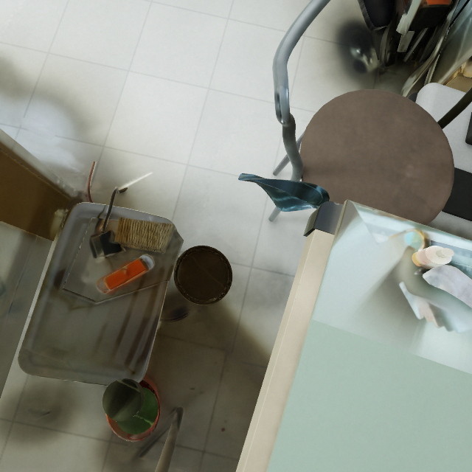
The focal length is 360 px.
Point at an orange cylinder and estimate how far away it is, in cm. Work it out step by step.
Pixel: (127, 276)
Opposite edges: (106, 285), (146, 263)
Span in pixels = sqrt((146 - 106)^2 + (285 - 263)^2) = 46 px
True span ≈ 11.5 cm
Distance from the camera = focal length * true span / span in pixels = 360 * 11.5 / 46 = 90.0 cm
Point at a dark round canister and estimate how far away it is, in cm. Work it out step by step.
Pixel: (200, 263)
Opposite edges: (202, 245), (202, 305)
Span in pixels = 305 - 245 = 60 px
True span ≈ 16.6 cm
Distance from the camera = focal length * true span / span in pixels = 360 * 16.6 / 60 = 99.6 cm
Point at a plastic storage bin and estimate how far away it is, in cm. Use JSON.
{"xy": [127, 338], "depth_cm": 95.5}
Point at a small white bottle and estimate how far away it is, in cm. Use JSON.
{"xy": [427, 262], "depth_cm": 39.0}
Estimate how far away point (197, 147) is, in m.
1.29
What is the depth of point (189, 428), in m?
1.12
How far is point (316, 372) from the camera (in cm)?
38.8
